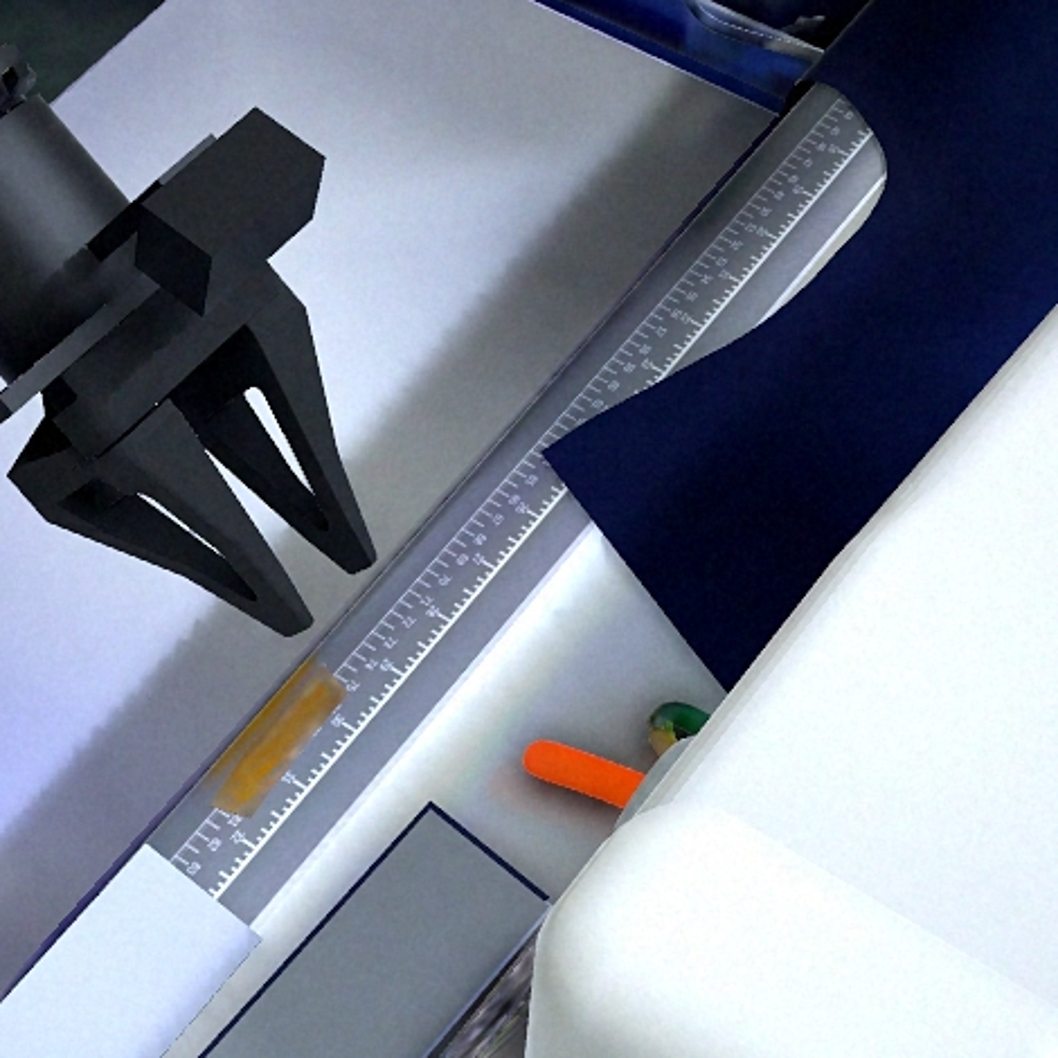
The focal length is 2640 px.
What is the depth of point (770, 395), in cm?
88.5
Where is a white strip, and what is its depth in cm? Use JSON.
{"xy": [165, 955], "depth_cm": 76.1}
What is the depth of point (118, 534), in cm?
71.6
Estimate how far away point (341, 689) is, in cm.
81.7
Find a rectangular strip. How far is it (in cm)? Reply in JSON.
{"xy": [433, 944], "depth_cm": 76.0}
